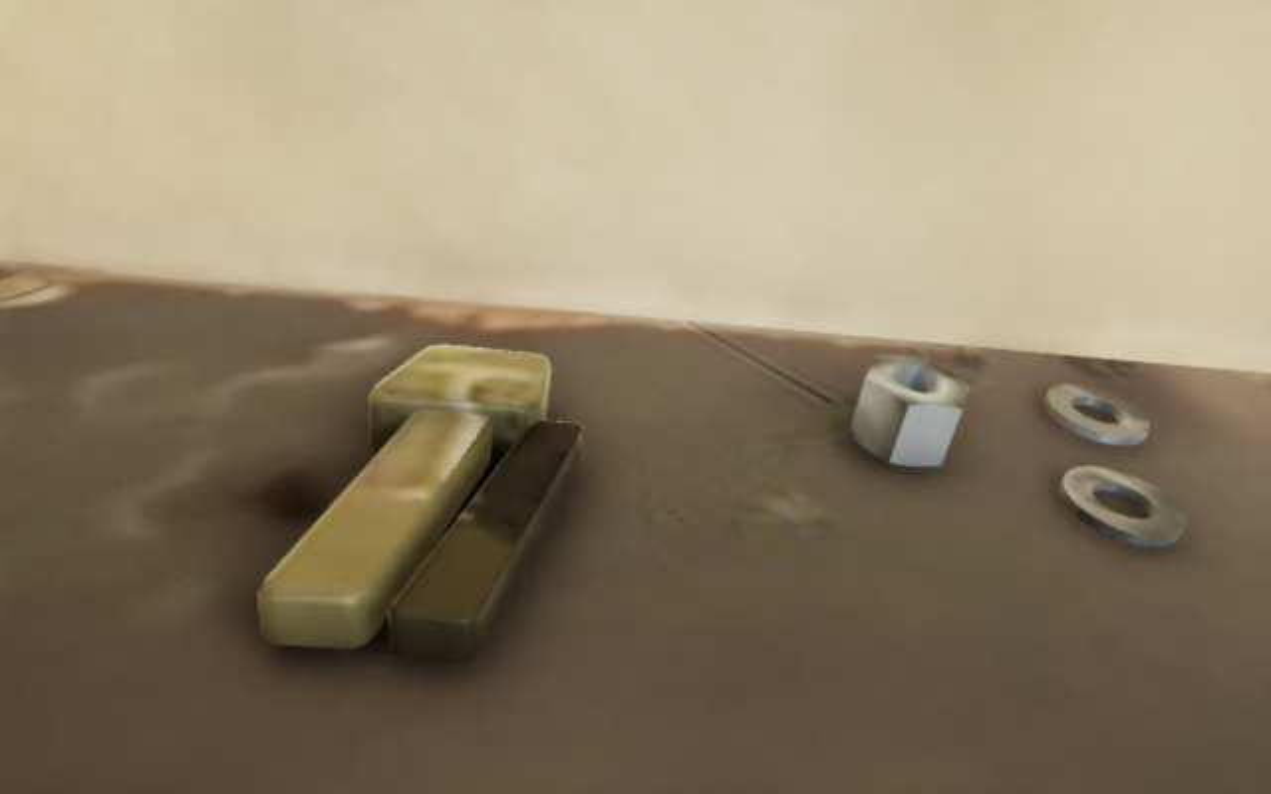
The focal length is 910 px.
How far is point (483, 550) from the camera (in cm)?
13.2
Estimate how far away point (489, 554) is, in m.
0.131
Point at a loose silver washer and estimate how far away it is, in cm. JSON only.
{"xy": [1107, 479], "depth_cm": 18.6}
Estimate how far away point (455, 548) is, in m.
0.132
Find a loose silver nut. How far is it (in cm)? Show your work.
Pixel: (906, 397)
Edges: (860, 395), (954, 427)
Span in the image = sqrt((954 - 860)^2 + (427 - 395)^2) = 99 px
Real span: about 1.9 cm
Distance = focal length * real span / span in the image = 910 * 1.9 / 99 = 17.5 cm
